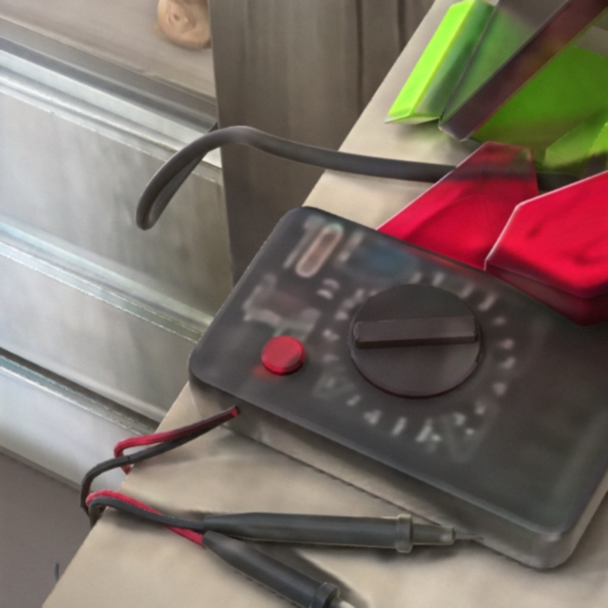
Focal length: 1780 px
Between pixel (459,466) and pixel (135,379), the one that lies farther from the camera is pixel (135,379).
The probe located at (288,530) sits 51 cm from the camera.
From where the picture was taken, the black multimeter located at (472,442) is about 51 cm away.
